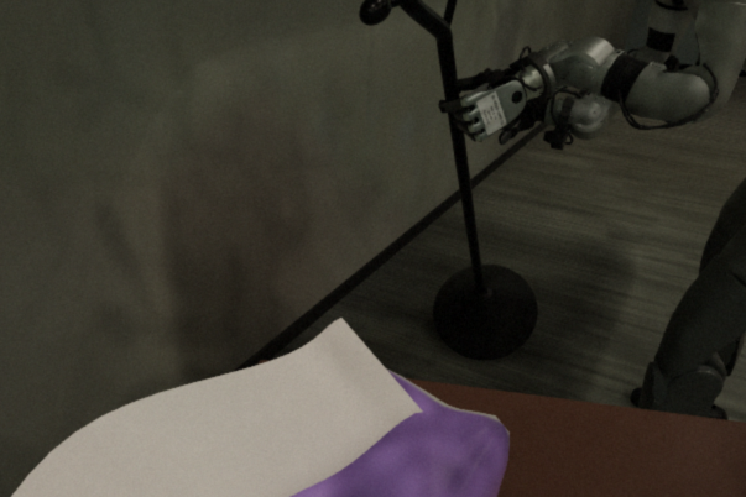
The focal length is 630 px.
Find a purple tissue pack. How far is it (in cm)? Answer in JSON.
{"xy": [321, 474], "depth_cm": 19.9}
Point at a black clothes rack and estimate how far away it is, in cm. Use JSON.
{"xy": [493, 312], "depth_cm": 158.6}
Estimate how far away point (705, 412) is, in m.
1.043
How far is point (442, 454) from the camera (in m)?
0.211
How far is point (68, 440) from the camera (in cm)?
16.7
